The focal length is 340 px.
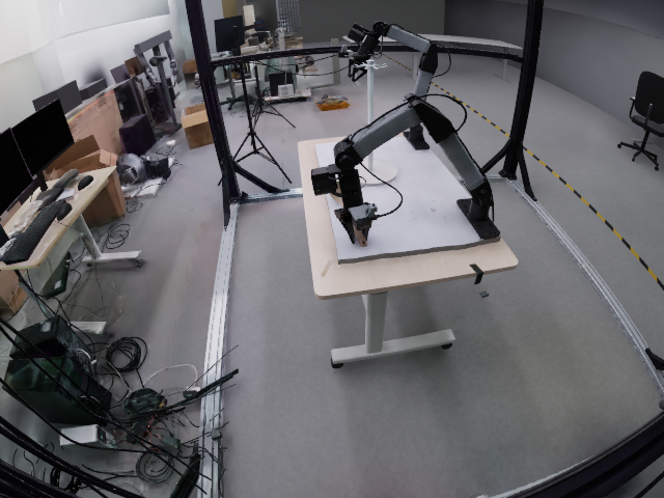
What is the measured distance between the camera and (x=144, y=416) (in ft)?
3.724

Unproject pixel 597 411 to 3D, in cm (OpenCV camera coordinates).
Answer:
(114.4, 70.1, 103.4)

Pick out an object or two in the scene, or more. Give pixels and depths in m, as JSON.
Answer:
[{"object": "light stand", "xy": [252, 134], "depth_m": 2.429}]

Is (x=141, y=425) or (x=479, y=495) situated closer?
(x=479, y=495)

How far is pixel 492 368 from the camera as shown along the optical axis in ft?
4.216

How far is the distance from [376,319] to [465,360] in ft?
1.691

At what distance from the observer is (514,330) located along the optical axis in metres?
1.418

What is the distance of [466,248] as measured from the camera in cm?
95.2

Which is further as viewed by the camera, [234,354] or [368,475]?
[234,354]

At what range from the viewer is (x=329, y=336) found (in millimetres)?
1483

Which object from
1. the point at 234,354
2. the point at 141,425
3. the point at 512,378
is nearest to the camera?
the point at 141,425

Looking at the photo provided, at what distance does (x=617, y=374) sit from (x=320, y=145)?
1808mm

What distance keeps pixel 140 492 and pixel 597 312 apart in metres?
2.294

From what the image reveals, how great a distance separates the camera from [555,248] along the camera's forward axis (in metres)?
1.817

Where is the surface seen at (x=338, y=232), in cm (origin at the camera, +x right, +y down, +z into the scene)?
(2.0, -4.8, 100.9)

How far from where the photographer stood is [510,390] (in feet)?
3.919

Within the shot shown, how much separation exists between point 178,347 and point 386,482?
42.92 inches

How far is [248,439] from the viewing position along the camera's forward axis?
1127mm
